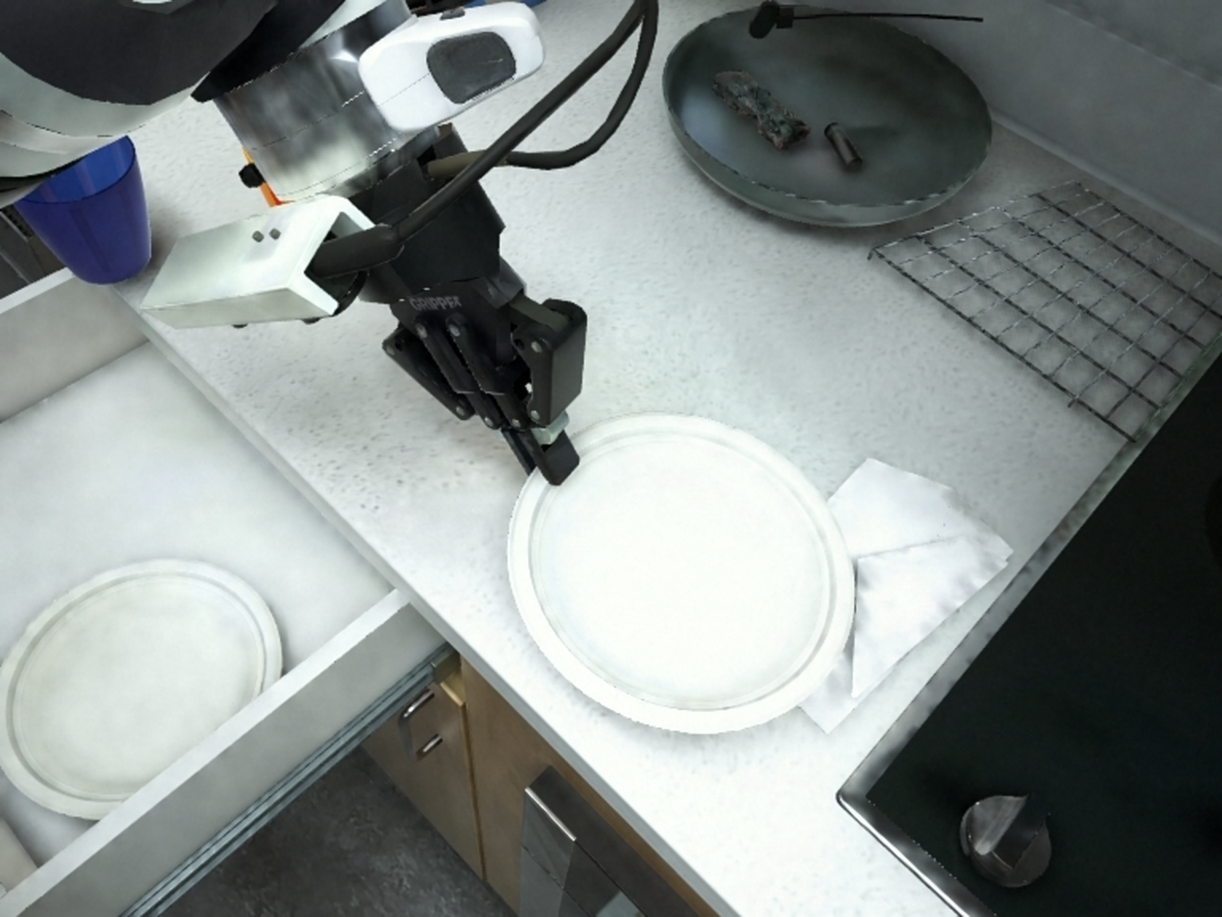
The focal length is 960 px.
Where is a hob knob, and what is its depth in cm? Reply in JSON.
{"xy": [1014, 846], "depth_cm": 43.5}
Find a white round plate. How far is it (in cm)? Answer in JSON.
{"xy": [659, 567], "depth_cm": 49.6}
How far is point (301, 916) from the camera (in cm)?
121.4
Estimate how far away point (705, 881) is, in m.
0.448
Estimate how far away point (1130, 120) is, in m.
0.739
